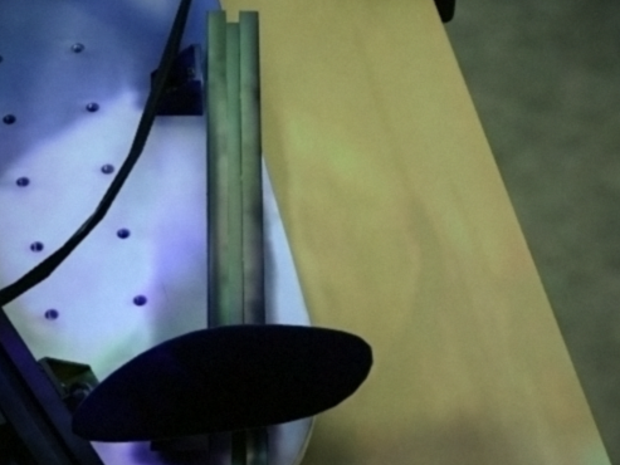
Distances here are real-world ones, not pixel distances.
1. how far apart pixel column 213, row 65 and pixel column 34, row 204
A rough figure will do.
0.1 meters
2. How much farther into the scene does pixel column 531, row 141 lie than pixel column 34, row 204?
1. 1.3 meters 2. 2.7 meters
1. 1.3 meters
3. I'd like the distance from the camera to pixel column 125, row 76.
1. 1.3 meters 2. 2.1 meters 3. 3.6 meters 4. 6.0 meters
1. 1.3 meters
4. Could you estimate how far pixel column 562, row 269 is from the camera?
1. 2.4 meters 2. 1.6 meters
1. 2.4 meters
